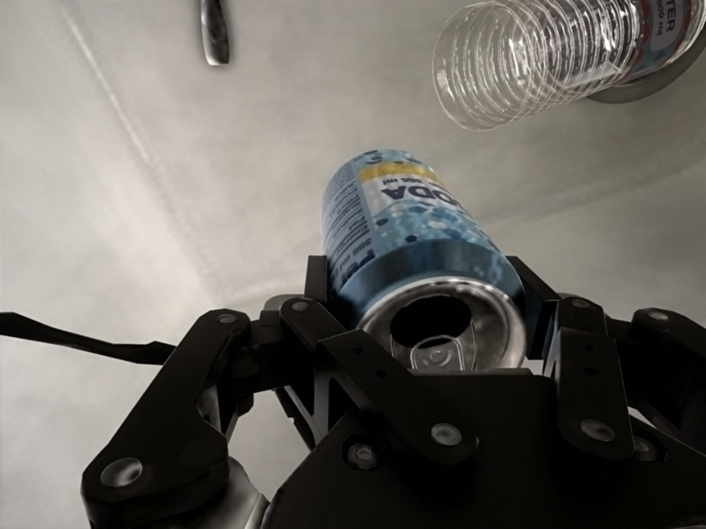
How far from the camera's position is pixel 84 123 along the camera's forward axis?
0.257 meters

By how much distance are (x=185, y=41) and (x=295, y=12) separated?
7.3 centimetres

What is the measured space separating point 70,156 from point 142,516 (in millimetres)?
235

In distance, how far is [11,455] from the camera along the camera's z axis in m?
0.165

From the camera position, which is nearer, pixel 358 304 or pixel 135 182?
pixel 358 304

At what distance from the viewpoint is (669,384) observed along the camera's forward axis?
11.6 cm

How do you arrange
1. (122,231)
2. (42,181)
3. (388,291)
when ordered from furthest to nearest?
1. (122,231)
2. (42,181)
3. (388,291)

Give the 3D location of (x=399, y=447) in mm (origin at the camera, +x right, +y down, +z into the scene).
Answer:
(8, 31, 73)

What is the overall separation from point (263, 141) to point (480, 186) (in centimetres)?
16.6

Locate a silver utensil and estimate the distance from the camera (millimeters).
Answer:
(214, 42), 272 millimeters

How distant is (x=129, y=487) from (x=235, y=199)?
10.95 inches

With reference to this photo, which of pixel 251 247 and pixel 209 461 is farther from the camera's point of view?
pixel 251 247

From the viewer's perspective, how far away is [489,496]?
0.068 meters

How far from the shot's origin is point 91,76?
10.75 inches

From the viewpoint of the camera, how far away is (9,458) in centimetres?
16.4

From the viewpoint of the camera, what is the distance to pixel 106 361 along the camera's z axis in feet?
0.734

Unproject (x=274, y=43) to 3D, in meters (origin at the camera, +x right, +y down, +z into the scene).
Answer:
(-0.051, -0.143, 0.280)

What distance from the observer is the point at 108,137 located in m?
0.276
